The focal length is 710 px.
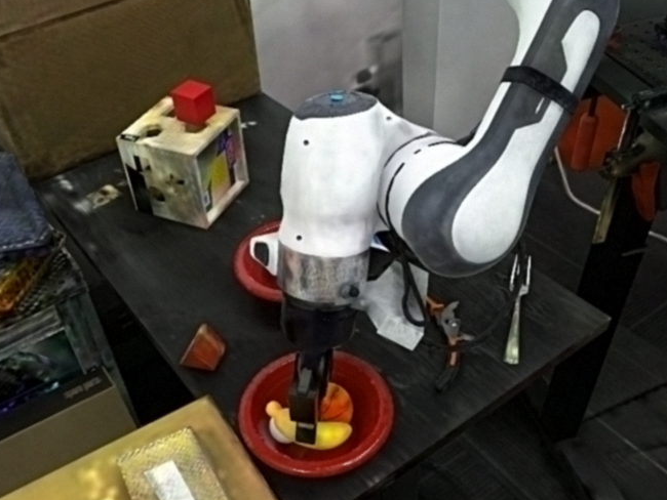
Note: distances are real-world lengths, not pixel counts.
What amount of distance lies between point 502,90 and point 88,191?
2.877 feet

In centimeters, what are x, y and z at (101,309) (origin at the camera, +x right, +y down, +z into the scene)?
(-68.0, 17.5, 202.8)

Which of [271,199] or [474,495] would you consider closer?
[271,199]

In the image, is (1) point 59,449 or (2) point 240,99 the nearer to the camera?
(1) point 59,449

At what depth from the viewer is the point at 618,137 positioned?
241.1 cm

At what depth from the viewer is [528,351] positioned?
0.92 metres

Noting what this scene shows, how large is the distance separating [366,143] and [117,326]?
156.6 centimetres

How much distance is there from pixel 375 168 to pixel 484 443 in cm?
119.7

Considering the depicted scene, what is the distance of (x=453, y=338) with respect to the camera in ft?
3.02

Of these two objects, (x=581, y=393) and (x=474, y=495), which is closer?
(x=581, y=393)

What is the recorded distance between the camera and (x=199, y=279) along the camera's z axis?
3.445 feet

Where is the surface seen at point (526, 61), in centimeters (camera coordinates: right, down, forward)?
(14.7, -14.3, 56.2)

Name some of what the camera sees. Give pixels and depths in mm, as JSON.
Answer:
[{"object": "red block", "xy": [200, 98], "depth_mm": 1094}, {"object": "wooden shape sorter box", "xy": [218, 179], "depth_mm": 1165}, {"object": "yellow banana toy", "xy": [328, 431], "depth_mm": 747}]

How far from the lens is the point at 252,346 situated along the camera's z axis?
94.1cm

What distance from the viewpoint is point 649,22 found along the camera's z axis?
114.9cm

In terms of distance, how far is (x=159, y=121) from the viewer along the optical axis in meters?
1.13

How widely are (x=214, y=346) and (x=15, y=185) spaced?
0.41 metres

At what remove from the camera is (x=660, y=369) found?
179.8cm
